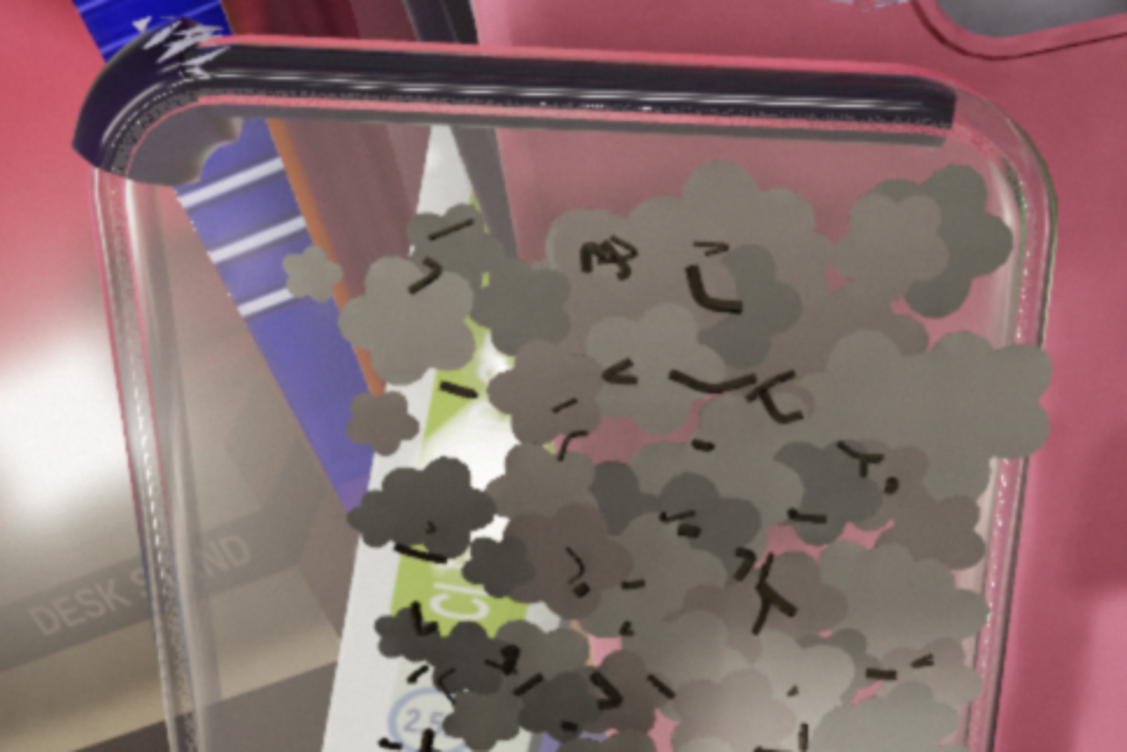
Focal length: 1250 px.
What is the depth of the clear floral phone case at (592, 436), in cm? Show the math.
Physical size ≈ 6.5 cm
Opposite edges: (123, 436), (1047, 436)
Apparent size = 1047 - 123 = 924 px
Distance from the camera = focal length · physical size / apparent size = 1250 · 6.5 / 924 = 8.8 cm
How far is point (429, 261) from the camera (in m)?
0.083
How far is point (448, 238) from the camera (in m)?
0.083
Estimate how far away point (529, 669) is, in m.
0.096
